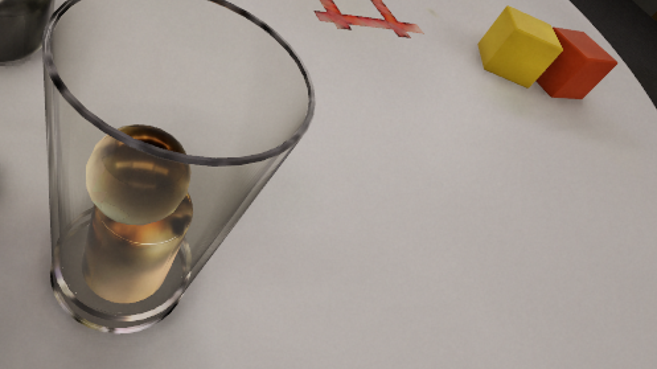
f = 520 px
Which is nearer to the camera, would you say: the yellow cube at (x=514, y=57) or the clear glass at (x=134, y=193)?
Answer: The clear glass is in front.
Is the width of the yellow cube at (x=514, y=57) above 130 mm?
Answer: no
